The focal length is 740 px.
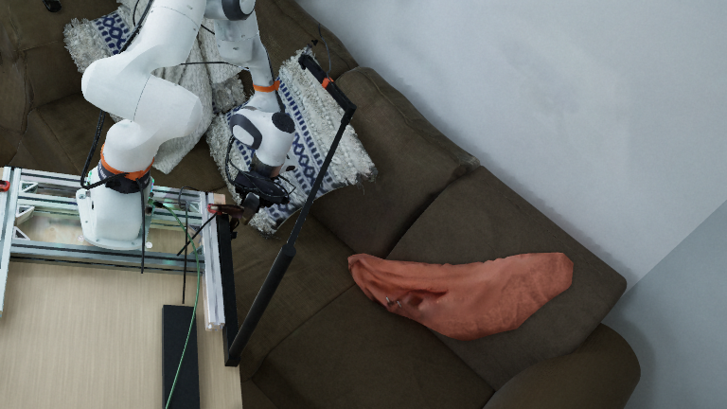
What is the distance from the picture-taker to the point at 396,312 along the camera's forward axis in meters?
2.327

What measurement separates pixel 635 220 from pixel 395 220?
2.487ft

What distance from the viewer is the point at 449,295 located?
2.263 m

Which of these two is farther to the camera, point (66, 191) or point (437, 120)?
point (437, 120)

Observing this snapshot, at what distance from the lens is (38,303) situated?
1613mm

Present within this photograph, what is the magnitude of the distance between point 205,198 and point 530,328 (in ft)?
3.401

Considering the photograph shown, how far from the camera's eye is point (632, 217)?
2.331 meters

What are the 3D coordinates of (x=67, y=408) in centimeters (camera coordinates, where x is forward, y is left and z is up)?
(148.8, 59.6, -41.1)

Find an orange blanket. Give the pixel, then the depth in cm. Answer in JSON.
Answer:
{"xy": [424, 290], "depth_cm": 230.3}

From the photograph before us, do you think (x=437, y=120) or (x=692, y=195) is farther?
(x=437, y=120)

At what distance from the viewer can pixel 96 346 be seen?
1.599 m

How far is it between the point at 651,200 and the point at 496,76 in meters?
0.626

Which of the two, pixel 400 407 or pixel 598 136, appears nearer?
pixel 400 407

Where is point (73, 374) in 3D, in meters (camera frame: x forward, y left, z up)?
(1.539, 0.605, -0.354)

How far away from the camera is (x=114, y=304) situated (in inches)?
66.35

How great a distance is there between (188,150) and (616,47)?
4.540ft

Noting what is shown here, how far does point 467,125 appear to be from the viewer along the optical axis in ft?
8.399

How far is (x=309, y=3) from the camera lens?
276.1cm
